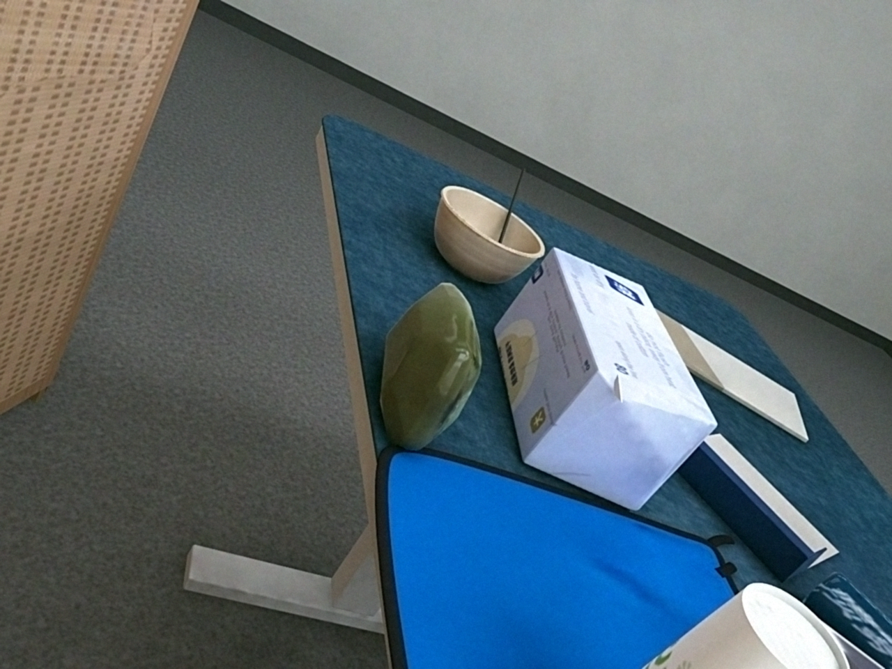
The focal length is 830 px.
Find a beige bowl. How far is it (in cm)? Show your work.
Pixel: (463, 240)
Opposite edges: (436, 212), (526, 268)
Size in pixels = sqrt((526 - 436)^2 + (268 - 212)^2) = 106 px
Actual size: about 10.7 cm
Distance = focal length * actual size / size in pixels = 830 * 10.7 / 106 = 83.8 cm
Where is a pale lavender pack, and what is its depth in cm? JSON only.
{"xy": [555, 348], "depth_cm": 65.6}
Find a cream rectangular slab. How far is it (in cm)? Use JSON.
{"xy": [692, 355], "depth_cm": 102.2}
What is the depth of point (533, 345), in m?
0.69
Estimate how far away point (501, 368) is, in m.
0.74
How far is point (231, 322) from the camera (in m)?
1.94
